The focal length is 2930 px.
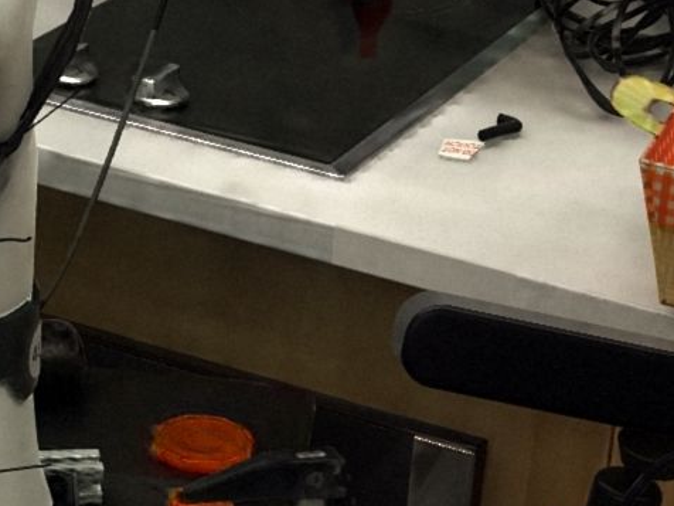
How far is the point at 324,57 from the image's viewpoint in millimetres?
2223

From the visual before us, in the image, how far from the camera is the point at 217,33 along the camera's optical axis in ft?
7.394

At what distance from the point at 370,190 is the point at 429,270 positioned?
0.102m

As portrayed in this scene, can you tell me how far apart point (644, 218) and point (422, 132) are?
7.78 inches

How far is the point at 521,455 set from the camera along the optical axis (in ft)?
6.514

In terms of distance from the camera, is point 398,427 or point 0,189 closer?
point 0,189

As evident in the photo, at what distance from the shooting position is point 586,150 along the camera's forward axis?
2114mm

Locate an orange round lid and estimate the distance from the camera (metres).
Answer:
(189, 442), 1.836 metres

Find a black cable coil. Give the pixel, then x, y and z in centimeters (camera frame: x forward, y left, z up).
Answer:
(608, 36), at (228.7, -21.2, 16.9)

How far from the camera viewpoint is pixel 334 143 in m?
2.071

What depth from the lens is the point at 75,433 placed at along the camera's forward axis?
1.855 m

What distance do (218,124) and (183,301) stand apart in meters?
0.131

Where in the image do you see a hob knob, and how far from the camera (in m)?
(172, 94), 2.115 m

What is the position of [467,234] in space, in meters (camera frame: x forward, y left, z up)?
(1.962, -0.088, 0.012)

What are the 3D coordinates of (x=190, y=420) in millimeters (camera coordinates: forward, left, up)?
(1865, 93, -106)

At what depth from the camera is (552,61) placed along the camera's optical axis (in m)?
2.277

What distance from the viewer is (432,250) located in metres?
1.935

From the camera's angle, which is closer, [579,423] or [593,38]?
[579,423]

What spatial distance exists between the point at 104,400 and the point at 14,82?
0.462m
